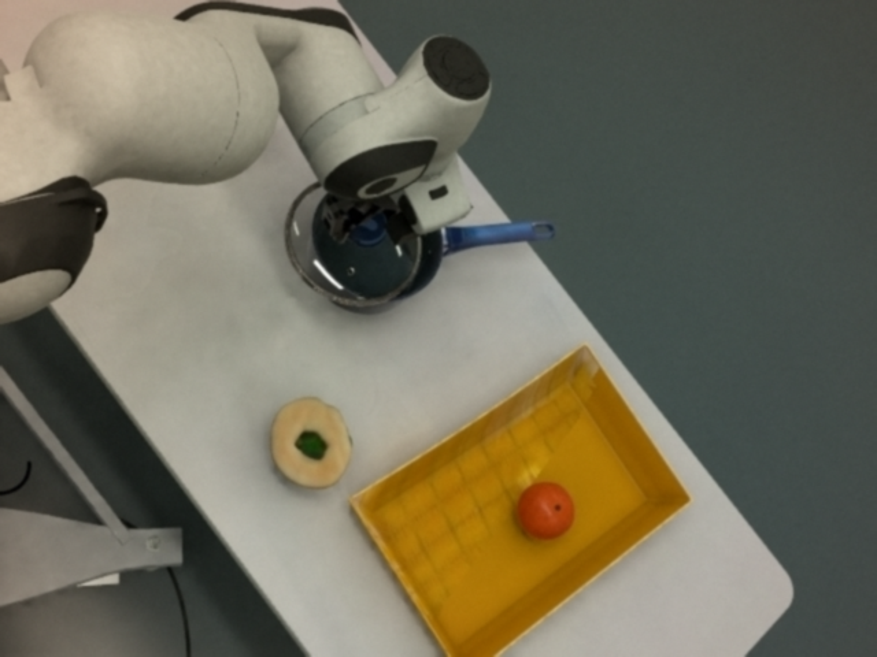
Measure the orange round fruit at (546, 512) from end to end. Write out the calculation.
Real size ≈ 7.3 cm
Endpoints: (546, 481), (546, 540)
Size in the image = 540 - 481 = 59 px
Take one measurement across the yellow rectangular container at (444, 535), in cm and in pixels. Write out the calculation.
Real size ≈ 39.1 cm
Endpoints: (404, 589), (646, 429)
Size in the image = √((646 - 404)² + (589 - 429)²) = 290 px
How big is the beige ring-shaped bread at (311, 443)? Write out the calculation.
Real size ≈ 11.1 cm
Endpoints: (311, 396), (311, 488)
Size in the image = 488 - 396 = 92 px
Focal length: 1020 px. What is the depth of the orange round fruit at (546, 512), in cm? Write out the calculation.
Depth = focal length · real size / size in the image = 1020 · 7.3 / 59 = 126.2 cm
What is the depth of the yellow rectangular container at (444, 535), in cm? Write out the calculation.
Depth = focal length · real size / size in the image = 1020 · 39.1 / 290 = 137.5 cm
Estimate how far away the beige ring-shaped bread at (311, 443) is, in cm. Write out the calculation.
Depth = focal length · real size / size in the image = 1020 · 11.1 / 92 = 123.1 cm
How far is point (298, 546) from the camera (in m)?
1.23
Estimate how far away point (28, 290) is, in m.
0.59
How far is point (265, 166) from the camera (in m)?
1.38
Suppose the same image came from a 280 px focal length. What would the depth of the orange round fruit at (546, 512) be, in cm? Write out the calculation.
Depth = focal length · real size / size in the image = 280 · 7.3 / 59 = 34.6 cm
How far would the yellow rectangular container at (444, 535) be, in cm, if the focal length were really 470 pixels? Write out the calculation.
Depth = focal length · real size / size in the image = 470 · 39.1 / 290 = 63.4 cm
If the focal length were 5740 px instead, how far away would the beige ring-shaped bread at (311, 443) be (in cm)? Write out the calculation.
Depth = focal length · real size / size in the image = 5740 · 11.1 / 92 = 692.5 cm
